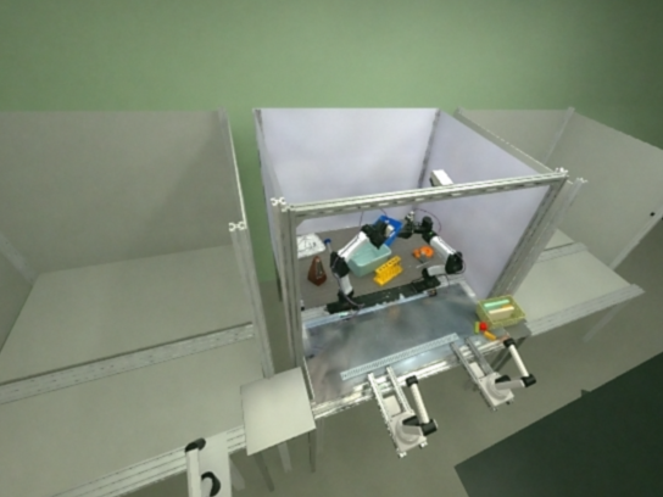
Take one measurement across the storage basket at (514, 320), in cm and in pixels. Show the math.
True size ≈ 27.9 cm
Edge pixels: (479, 316), (520, 307)
Size in the image = √((520 - 479)² + (316 - 307)²) = 42 px
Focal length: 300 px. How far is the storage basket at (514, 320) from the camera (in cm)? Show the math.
Distance = focal length × true size / size in the image = 300 × 27.9 / 42 = 199.3 cm
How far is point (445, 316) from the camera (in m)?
1.943
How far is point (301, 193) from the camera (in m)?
2.168
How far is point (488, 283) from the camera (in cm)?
200.9
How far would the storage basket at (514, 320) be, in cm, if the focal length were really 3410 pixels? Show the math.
Distance = focal length × true size / size in the image = 3410 × 27.9 / 42 = 2265.2 cm
